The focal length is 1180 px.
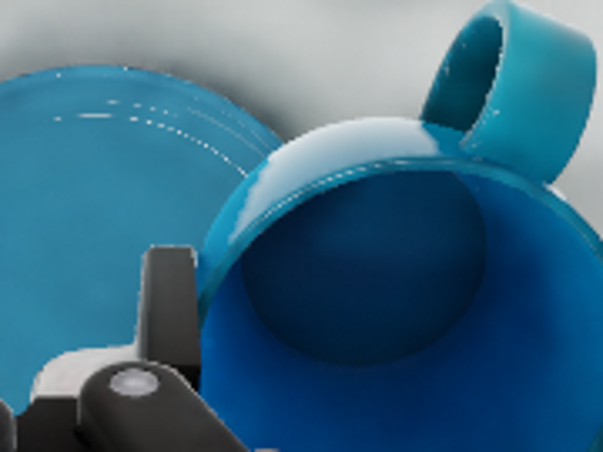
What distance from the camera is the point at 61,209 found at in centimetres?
23.0

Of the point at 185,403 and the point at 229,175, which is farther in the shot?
the point at 229,175

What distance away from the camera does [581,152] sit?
239 mm

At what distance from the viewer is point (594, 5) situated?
0.228 metres

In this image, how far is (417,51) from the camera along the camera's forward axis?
0.750 ft

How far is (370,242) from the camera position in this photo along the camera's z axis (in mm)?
189

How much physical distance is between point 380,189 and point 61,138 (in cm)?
7.1

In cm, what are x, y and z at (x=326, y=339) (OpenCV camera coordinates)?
(0.4, 1.8, 19.5)

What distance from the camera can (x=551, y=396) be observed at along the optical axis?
0.176 meters

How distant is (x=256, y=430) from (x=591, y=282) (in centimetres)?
5.2

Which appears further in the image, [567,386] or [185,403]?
[567,386]

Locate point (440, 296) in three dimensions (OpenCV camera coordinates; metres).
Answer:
(0.022, 0.011, 0.194)

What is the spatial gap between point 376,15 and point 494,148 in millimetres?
84

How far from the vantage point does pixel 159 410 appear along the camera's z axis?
117mm

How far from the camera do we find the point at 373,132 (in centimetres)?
15.5

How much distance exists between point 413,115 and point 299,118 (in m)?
0.022
